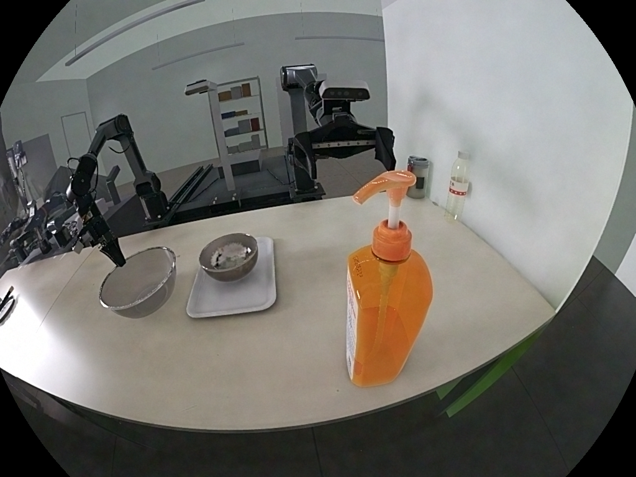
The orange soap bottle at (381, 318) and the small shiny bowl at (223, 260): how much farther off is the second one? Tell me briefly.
It's 34.4 cm farther away.
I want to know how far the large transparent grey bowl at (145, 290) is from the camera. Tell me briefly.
48.3 cm or so.
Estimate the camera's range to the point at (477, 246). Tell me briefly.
Its depth is about 54.1 cm.
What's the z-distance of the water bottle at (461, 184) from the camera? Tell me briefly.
Looks like 56.3 cm.
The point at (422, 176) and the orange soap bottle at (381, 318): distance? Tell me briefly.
~69.8 cm
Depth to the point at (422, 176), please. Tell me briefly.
I'd estimate 74.9 cm.
